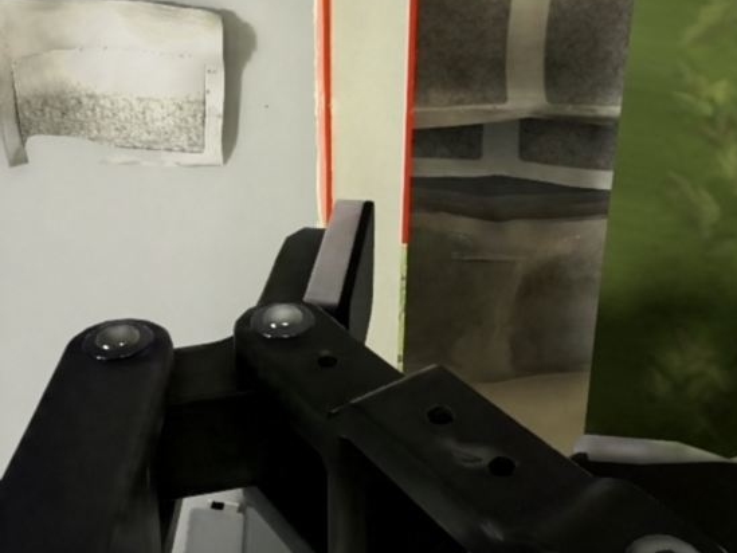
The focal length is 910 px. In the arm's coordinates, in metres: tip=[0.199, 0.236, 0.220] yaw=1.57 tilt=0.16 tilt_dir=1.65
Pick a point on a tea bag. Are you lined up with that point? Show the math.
Tea bag: pixel (161, 71)
Going straight down, the gripper lands at: (479, 60)
Offset right in the image ≈ -0.102 m
Offset up in the image ≈ -0.021 m
Image right, in the arm's axes = (cos(yaw), sin(yaw)) = (cos(1.57), sin(1.57)) = (0.001, 1.000)
Image up, in the arm's axes = (-sin(yaw), cos(yaw)) = (-1.000, 0.001)
Move = offset right × image right + offset up × image up = -0.102 × (0.001, 1.000) + (-0.021) × (-1.000, 0.001) = (0.021, -0.102) m
Goal = tip + move = (0.199, 0.236) + (0.021, -0.102) = (0.220, 0.134) m
Distance to move = √(0.021² + (-0.102)²) = 0.104 m
Lined up (within 0.02 m)? 0.104 ≥ 0.02, so no
